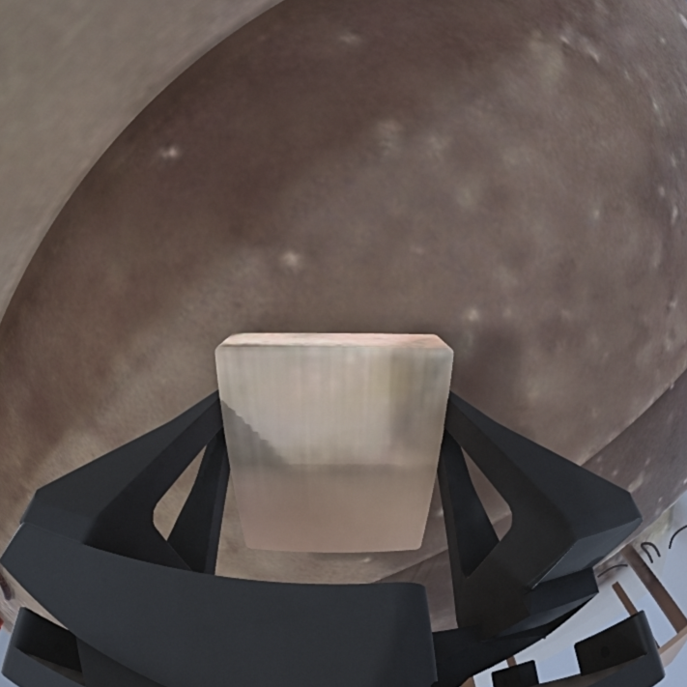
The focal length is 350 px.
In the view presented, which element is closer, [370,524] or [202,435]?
[202,435]

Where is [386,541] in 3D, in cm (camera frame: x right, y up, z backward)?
(1.7, -7.6, -11.7)

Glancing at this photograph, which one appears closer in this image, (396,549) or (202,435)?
(202,435)

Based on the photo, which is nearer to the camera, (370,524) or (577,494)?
(577,494)

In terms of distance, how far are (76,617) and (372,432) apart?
0.297 ft

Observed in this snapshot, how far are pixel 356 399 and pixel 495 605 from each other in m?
0.069

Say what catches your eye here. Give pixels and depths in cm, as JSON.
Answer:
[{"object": "pale wooden block", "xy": [319, 449], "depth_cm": 10.5}]

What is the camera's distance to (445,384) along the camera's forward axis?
10.0 centimetres

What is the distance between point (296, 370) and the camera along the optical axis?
3.85 inches

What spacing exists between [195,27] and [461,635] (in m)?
0.183

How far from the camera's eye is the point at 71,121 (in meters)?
0.063

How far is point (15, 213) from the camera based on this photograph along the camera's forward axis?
0.071 metres

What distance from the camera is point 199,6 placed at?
0.191 feet

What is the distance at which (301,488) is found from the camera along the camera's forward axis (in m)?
0.109

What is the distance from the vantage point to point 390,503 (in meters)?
0.112

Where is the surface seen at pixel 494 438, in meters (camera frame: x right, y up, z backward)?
(0.035, -0.022, -0.073)

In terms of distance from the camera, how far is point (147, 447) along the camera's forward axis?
0.065 metres

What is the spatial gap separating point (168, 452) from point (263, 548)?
7.6 centimetres
